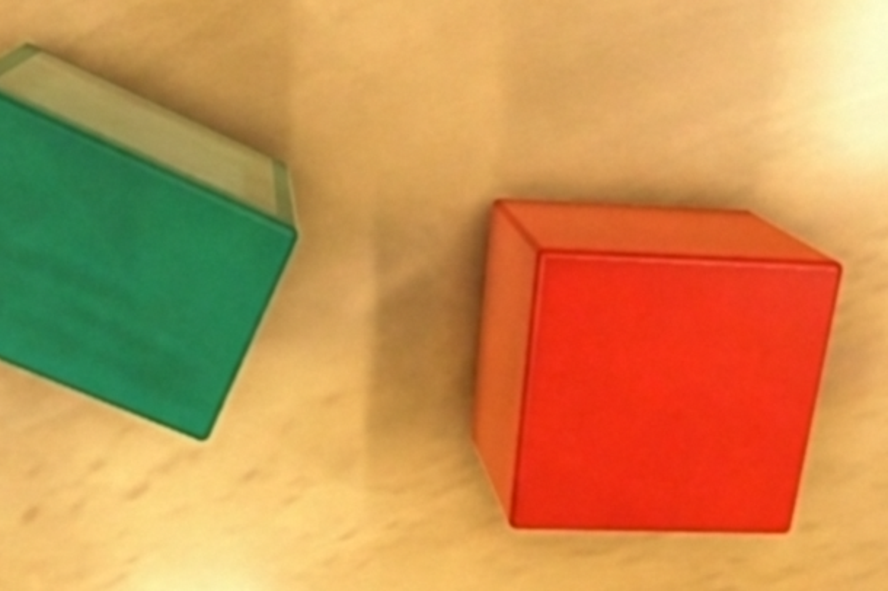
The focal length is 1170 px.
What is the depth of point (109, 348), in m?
0.128
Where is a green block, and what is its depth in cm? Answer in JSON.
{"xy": [16, 194], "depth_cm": 12.1}
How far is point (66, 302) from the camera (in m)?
0.126
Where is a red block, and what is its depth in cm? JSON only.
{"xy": [684, 352], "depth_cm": 14.1}
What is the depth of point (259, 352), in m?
0.170
